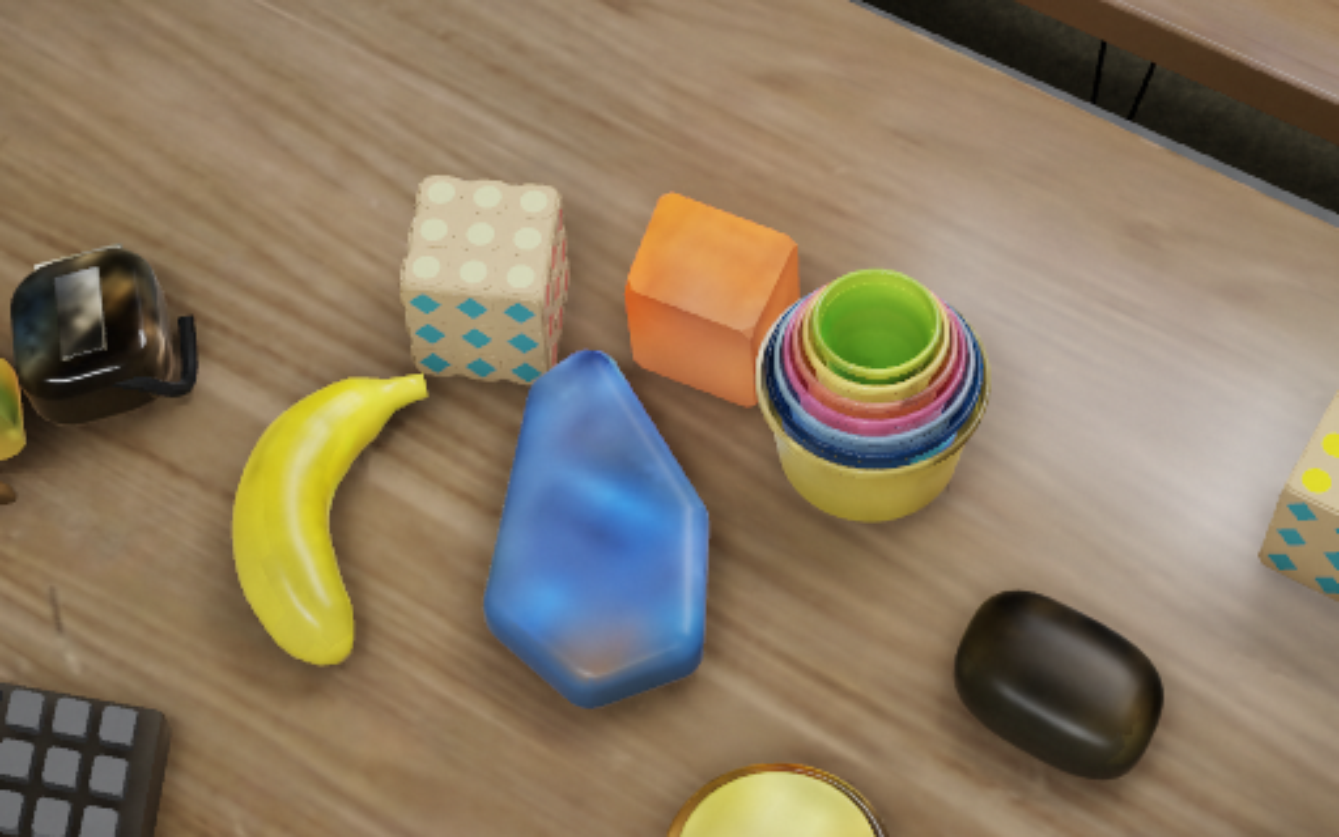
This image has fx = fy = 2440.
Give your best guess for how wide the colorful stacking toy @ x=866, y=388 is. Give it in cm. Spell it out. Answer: Nine centimetres.
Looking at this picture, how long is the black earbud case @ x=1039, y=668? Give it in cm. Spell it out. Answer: Eight centimetres.
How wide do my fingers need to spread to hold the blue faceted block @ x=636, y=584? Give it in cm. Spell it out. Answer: Eight centimetres.
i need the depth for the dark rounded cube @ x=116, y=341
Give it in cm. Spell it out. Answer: Ninety-five centimetres.
